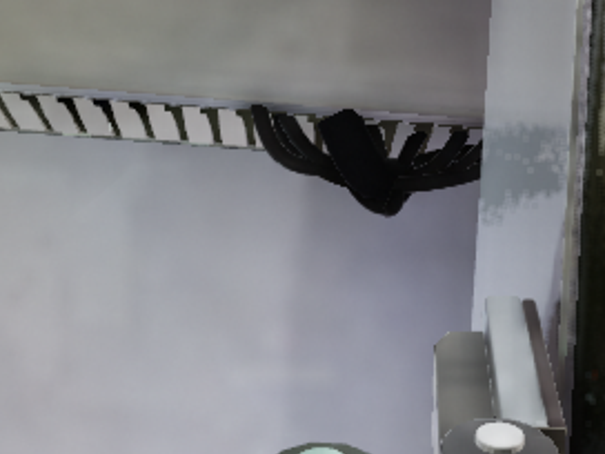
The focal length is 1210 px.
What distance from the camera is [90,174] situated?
0.47 m

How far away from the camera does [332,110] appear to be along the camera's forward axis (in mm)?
415

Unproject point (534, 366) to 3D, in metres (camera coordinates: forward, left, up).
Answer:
(0.143, -0.028, -0.017)

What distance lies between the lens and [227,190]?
46.6cm

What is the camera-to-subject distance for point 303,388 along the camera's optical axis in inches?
17.68

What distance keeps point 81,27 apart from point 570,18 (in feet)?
0.94

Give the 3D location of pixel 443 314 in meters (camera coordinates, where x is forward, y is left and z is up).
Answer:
(0.452, -0.053, -0.033)

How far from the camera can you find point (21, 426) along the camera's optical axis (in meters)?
0.45

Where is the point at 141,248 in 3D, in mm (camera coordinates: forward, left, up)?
(463, 61, -8)

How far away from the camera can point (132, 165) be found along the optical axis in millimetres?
469

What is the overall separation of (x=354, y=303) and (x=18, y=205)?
5.23 inches

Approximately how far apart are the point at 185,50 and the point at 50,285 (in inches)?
4.24

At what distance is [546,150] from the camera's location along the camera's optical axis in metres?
0.17

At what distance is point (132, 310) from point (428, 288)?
0.366 feet

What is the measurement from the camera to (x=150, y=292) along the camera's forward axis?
0.46 meters

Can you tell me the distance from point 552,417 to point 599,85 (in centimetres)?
4.5

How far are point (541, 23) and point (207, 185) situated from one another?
0.29 meters

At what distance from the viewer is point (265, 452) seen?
17.53 inches
